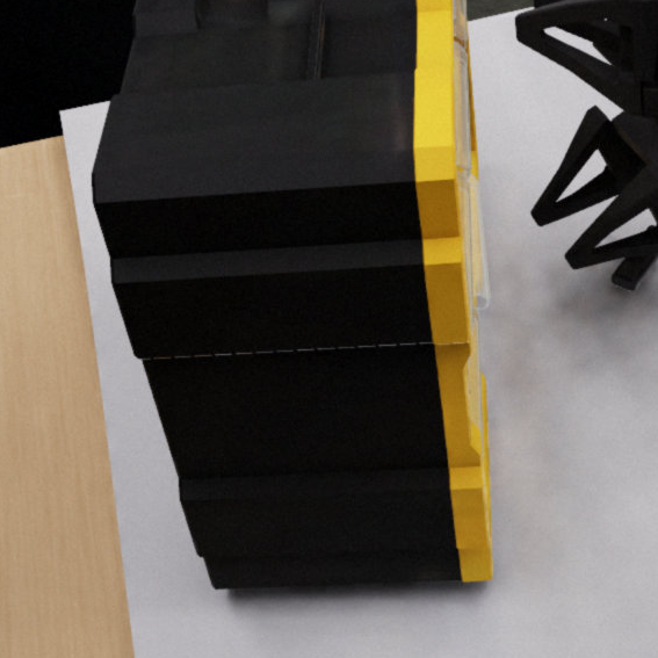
> Say the depth of pixel (96, 354).
~101.8 cm
> Say the depth of pixel (121, 635).
~87.8 cm
> Say the depth of pixel (77, 6).
~212.3 cm
> Say the depth of pixel (214, 316).
~67.9 cm
> Say the depth of pixel (341, 205).
~64.0 cm
